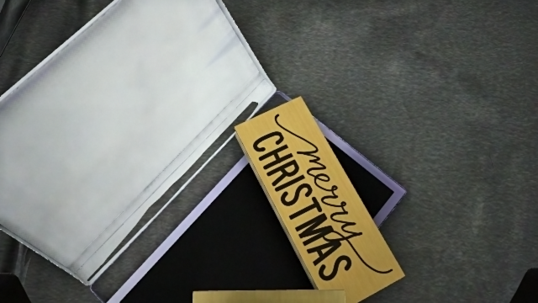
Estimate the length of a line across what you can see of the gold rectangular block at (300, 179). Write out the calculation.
Real span ≈ 13.5 cm
Opposite edges: (263, 113), (368, 297)
Span in the image = √((368 − 263)² + (297 − 113)²) = 212 px
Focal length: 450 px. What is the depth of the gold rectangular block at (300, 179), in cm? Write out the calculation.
Distance from the camera = focal length × real span / span in the image = 450 × 13.5 / 212 = 28.7 cm
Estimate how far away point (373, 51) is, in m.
0.36
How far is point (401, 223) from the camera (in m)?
0.32
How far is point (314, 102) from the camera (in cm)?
34.7
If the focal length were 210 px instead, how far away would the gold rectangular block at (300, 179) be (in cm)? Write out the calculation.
Distance from the camera = focal length × real span / span in the image = 210 × 13.5 / 212 = 13.4 cm
